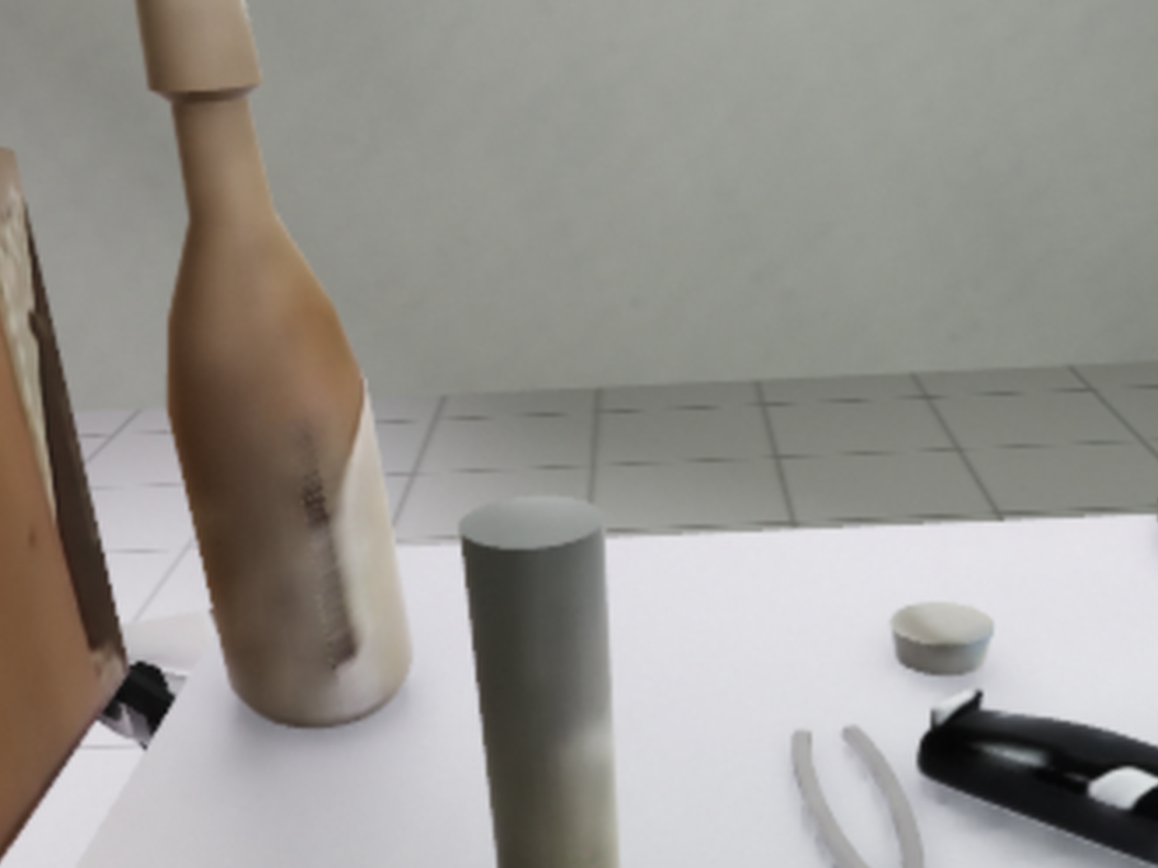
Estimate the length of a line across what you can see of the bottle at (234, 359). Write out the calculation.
True span ≈ 7.3 cm
Endpoints: (167, 373), (345, 337)
Span in pixels = √((345 − 167)² + (373 − 337)²) = 182 px
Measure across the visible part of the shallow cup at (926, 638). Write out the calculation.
True span ≈ 4.2 cm
Endpoints: (892, 638), (989, 638)
Span in pixels = 989 − 892 = 97 px
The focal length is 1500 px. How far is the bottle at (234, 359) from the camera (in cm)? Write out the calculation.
Depth = focal length × true span / span in pixels = 1500 × 7.3 / 182 = 60.2 cm
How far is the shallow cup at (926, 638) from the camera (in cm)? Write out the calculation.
Depth = focal length × true span / span in pixels = 1500 × 4.2 / 97 = 64.9 cm
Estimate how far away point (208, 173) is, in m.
0.580
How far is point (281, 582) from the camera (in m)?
0.621
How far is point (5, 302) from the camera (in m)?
0.633
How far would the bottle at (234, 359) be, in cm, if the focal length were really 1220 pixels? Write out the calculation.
Depth = focal length × true span / span in pixels = 1220 × 7.3 / 182 = 48.9 cm
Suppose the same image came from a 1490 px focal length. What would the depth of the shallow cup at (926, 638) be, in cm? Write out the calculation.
Depth = focal length × true span / span in pixels = 1490 × 4.2 / 97 = 64.5 cm
